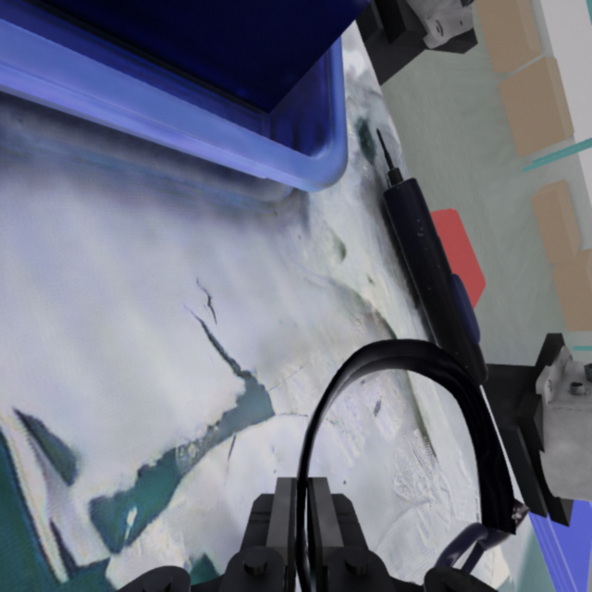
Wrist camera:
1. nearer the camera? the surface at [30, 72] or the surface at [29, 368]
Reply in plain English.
The surface at [30, 72] is closer to the camera.
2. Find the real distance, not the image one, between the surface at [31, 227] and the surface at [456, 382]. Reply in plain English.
About 23.4 cm apart.
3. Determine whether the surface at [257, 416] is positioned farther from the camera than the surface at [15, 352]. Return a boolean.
true
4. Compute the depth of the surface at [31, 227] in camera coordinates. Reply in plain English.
The surface at [31, 227] sits about 11.2 cm away.
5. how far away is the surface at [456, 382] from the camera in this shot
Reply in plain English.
The depth is 19.4 cm.
